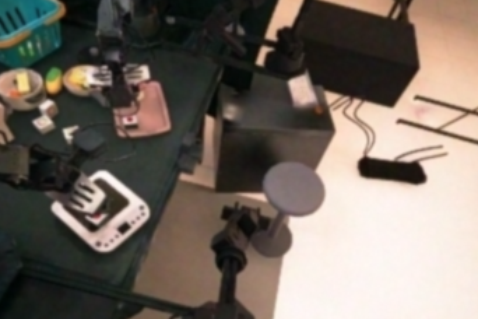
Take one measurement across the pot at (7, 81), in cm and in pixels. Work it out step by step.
Real span ≈ 12.4 cm
Opposite edges: (0, 96), (43, 83)
Span in the image = √((43 - 0)² + (96 - 83)²) = 45 px
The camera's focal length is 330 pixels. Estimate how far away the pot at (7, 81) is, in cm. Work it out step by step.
Distance = focal length · real span / span in the image = 330 · 12.4 / 45 = 90.9 cm
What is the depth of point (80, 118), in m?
0.951
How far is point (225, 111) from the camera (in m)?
1.410
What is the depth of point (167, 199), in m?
0.849
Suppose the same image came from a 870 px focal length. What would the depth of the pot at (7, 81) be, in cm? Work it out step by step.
Distance = focal length · real span / span in the image = 870 · 12.4 / 45 = 239.7 cm
